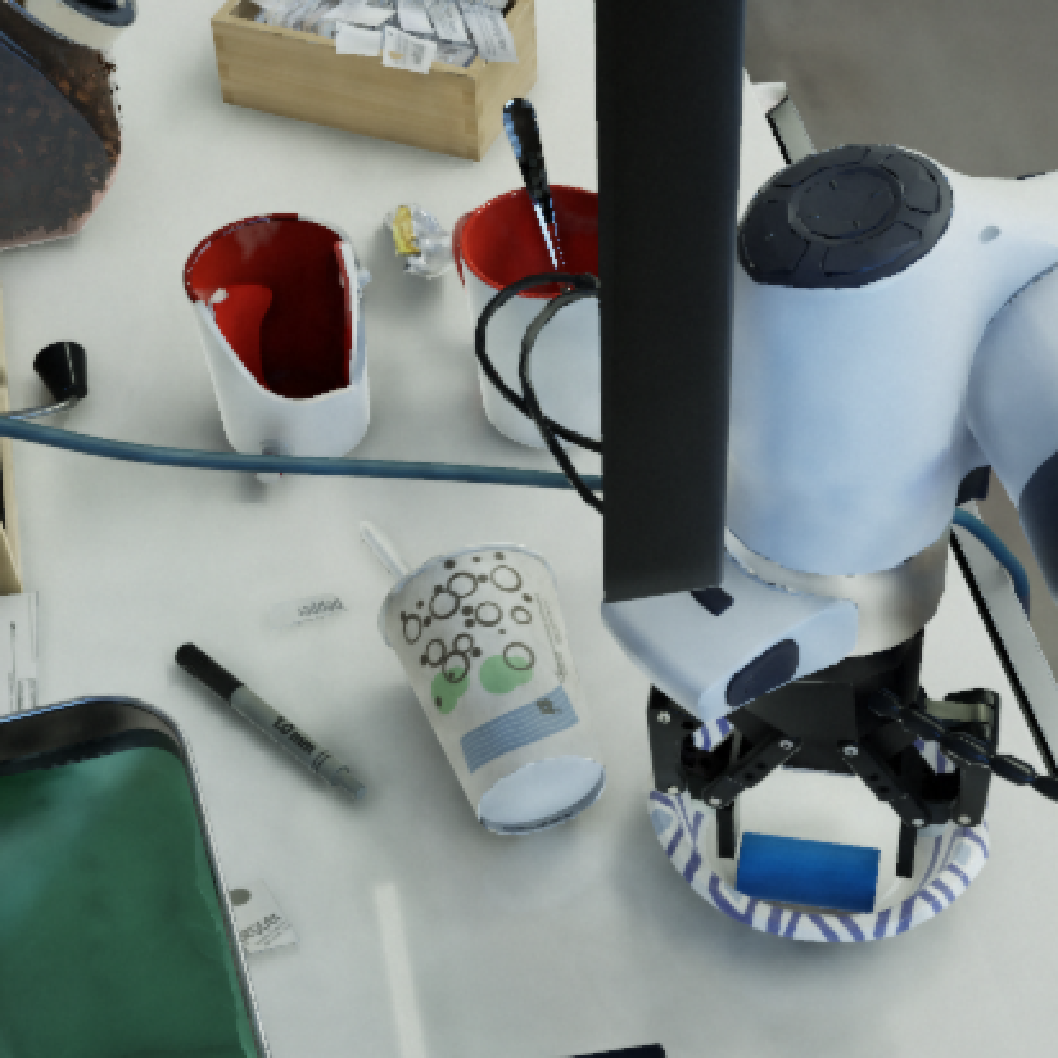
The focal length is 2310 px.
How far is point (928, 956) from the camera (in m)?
1.00
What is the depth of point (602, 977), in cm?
100.4
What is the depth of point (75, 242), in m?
1.35
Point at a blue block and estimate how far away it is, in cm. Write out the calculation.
Position in the image: (843, 876)
Opposite edges: (737, 863), (878, 882)
Apparent span = sqrt((878 - 737)**2 + (882 - 863)**2) = 142 px
Physical span ~ 6.1 cm
Distance = focal length * physical span / apparent span = 2310 * 6.1 / 142 = 99.2 cm
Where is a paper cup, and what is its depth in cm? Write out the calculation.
Position in the image: (496, 735)
Opposite edges: (442, 552), (574, 816)
Apparent span = sqrt((574 - 442)**2 + (816 - 552)**2) = 295 px
Physical span ~ 13.5 cm
Distance = focal length * physical span / apparent span = 2310 * 13.5 / 295 = 105.7 cm
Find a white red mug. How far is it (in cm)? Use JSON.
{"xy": [247, 417], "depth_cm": 119.2}
